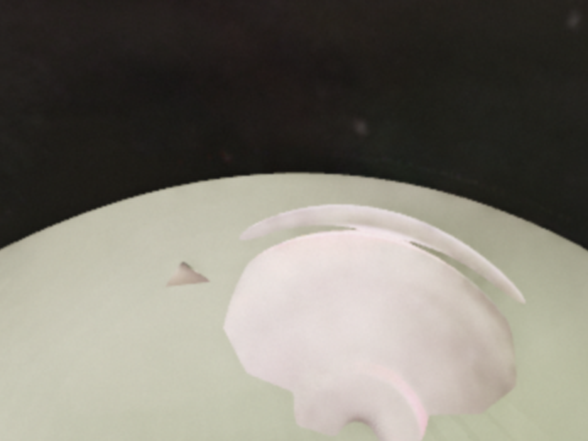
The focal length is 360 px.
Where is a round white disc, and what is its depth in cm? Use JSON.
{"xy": [338, 293], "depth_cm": 8.2}
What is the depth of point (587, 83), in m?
0.087
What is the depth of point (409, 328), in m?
0.080
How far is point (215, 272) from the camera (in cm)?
8.7
